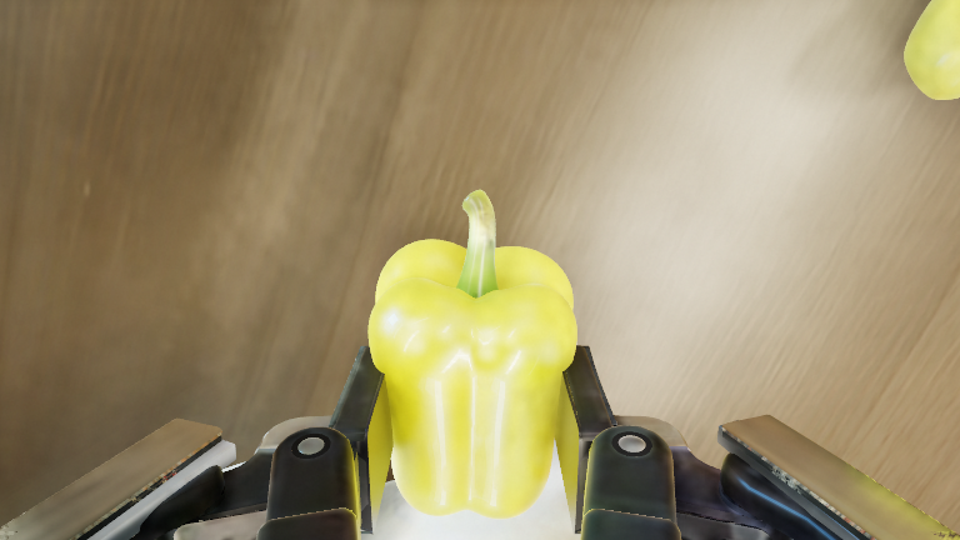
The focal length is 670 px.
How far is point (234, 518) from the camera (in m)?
0.097
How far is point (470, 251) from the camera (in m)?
0.139
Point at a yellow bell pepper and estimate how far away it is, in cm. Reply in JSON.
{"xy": [485, 380], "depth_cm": 12.8}
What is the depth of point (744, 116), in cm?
19.5
